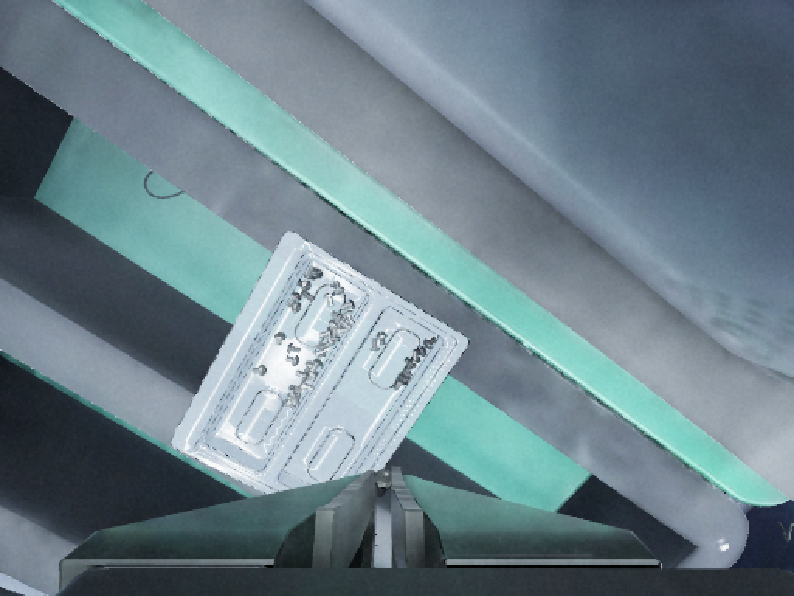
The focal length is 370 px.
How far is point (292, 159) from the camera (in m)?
0.196
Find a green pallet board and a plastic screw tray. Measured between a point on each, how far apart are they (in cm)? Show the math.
Green pallet board: pixel (655, 421), depth ≈ 23.3 cm
Plastic screw tray: pixel (340, 415), depth ≈ 22.3 cm
Difference in the image plane ≈ 19.7 cm
Depth difference = 23.3 - 22.3 = 1.0 cm
Distance = √(difference in the image plane² + depth difference²) = √(19.7² + 1.0²) = 19.7 cm
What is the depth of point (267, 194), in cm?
19.7
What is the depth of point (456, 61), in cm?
12.3
